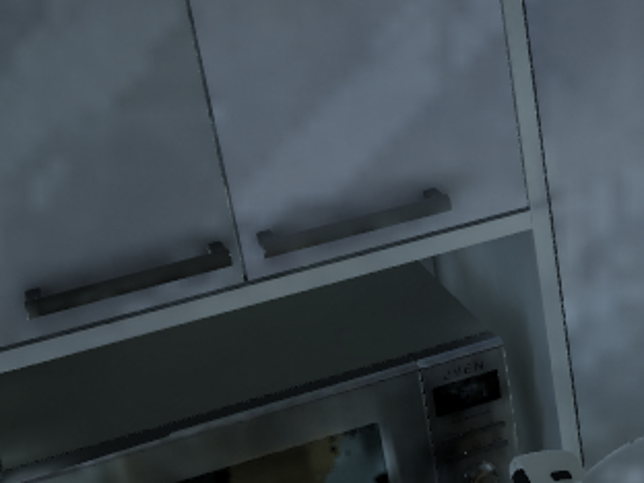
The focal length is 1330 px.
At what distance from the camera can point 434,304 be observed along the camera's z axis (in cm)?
140.3

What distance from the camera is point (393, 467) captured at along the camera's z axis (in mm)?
1300

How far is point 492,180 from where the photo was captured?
4.016 ft

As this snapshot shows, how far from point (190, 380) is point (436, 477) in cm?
26.0

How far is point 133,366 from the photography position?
139.5 centimetres

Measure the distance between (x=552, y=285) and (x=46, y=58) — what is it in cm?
51.4

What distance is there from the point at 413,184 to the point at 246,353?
284 mm

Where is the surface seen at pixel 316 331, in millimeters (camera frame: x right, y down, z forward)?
(-5, 93, 1394)

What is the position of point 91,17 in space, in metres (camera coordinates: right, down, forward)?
(-0.185, -0.181, 1.092)

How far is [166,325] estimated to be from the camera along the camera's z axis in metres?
1.188

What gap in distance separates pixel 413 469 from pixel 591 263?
26.5cm

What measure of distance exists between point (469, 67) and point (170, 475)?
46.0 centimetres

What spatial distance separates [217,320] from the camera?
1466 millimetres

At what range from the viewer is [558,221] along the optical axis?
1.254 m

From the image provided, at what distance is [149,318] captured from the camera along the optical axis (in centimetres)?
118.3

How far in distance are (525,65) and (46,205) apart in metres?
0.437

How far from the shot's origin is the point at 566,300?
128.2 centimetres

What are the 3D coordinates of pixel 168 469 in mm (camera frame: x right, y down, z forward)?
(-138, 207, 1240)
